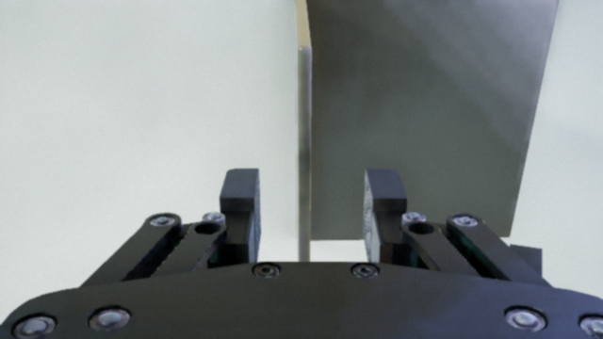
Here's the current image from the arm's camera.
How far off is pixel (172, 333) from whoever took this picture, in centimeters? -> 8.9 centimeters
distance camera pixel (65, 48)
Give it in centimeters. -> 17.2 centimeters
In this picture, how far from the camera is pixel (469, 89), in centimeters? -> 18.1 centimeters
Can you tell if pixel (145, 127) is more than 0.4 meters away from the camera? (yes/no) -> No
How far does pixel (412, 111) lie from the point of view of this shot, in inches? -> 7.2 inches
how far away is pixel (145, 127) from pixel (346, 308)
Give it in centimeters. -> 11.0 centimeters
